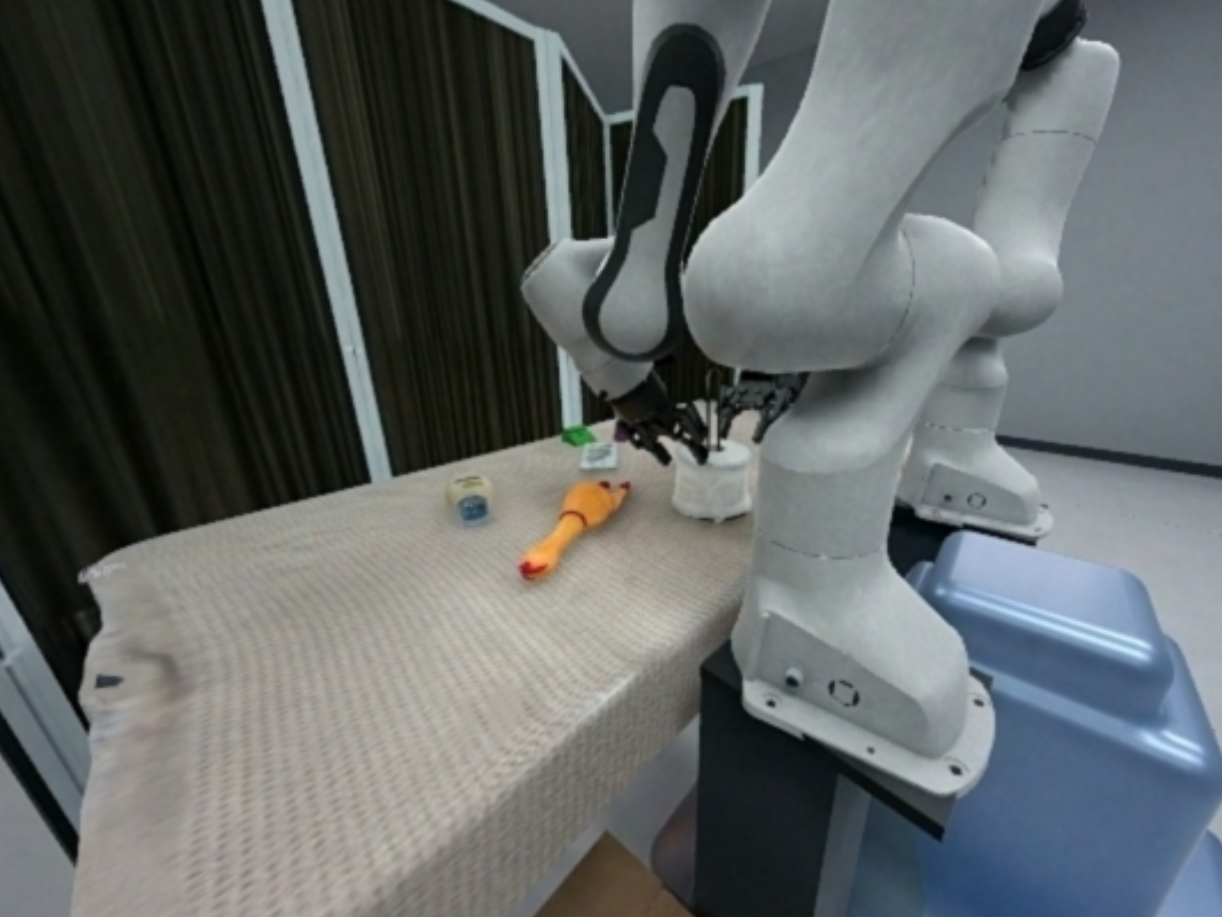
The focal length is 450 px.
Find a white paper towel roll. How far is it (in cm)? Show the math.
Position in the image: (730, 480)
Endpoints: (676, 480), (747, 480)
Size in pixels = 747 - 676 = 71 px
Actual size ≈ 11.5 cm
Distance from the camera = focal length × actual size / size in pixels = 450 × 11.5 / 71 = 72.9 cm
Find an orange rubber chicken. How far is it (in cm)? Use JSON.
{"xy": [576, 507], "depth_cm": 68.0}
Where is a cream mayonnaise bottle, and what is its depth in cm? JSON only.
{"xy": [461, 498], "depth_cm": 72.1}
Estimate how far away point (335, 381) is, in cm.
100.2
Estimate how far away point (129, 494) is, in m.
0.75
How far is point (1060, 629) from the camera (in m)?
0.45
